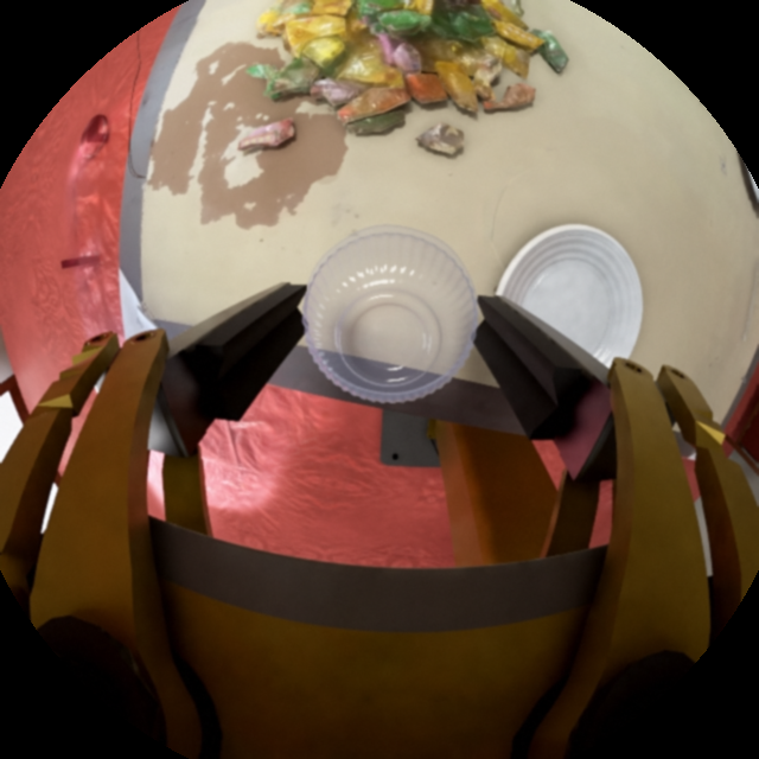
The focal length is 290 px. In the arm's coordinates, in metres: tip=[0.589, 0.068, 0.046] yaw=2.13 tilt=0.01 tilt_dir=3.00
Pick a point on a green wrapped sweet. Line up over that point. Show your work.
Green wrapped sweet: at (292, 80)
Going straight down, the gripper lands at: (391, 286)
Error right in the image ≈ -0.062 m
Error up in the image ≈ 0.131 m
Image right, in the arm's axes = (cos(yaw), sin(yaw)) = (cos(2.13), sin(2.13)) = (-0.531, 0.848)
Image up, in the arm's axes = (-sin(yaw), cos(yaw)) = (-0.848, -0.531)
Move = error right * image right + error up * image up = -0.062 * (-0.531, 0.848) + 0.131 * (-0.848, -0.531) = (-0.078, -0.122) m
Target = tip + move = (0.589, 0.068) + (-0.078, -0.122) = (0.511, -0.054) m
Length of the move = sqrt((-0.078)^2 + (-0.122)^2) = 0.145 m
Lined up before moving (within 0.02 m)? 0.145 >= 0.02, so no
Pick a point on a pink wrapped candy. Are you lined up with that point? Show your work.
Pink wrapped candy: at (408, 59)
Going straight down, the gripper lands at: (391, 286)
Error right in the image ≈ 0.003 m
Error up in the image ≈ 0.144 m
Image right, in the arm's axes = (cos(yaw), sin(yaw)) = (cos(2.13), sin(2.13)) = (-0.531, 0.848)
Image up, in the arm's axes = (-sin(yaw), cos(yaw)) = (-0.848, -0.531)
Move = error right * image right + error up * image up = 0.003 * (-0.531, 0.848) + 0.144 * (-0.848, -0.531) = (-0.124, -0.074) m
Target = tip + move = (0.589, 0.068) + (-0.124, -0.074) = (0.465, -0.006) m
Length of the move = sqrt((-0.124)^2 + (-0.074)^2) = 0.144 m
Lined up (within 0.02 m)? 0.144 >= 0.02, so no
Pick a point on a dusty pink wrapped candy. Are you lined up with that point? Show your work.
Dusty pink wrapped candy: at (521, 96)
Going straight down, the gripper lands at: (391, 286)
Error right in the image ≈ 0.070 m
Error up in the image ≈ 0.134 m
Image right, in the arm's axes = (cos(yaw), sin(yaw)) = (cos(2.13), sin(2.13)) = (-0.531, 0.848)
Image up, in the arm's axes = (-sin(yaw), cos(yaw)) = (-0.848, -0.531)
Move = error right * image right + error up * image up = 0.070 * (-0.531, 0.848) + 0.134 * (-0.848, -0.531) = (-0.151, -0.012) m
Target = tip + move = (0.589, 0.068) + (-0.151, -0.012) = (0.438, 0.056) m
Length of the move = sqrt((-0.151)^2 + (-0.012)^2) = 0.151 m
Lined up (within 0.02 m)? 0.151 >= 0.02, so no
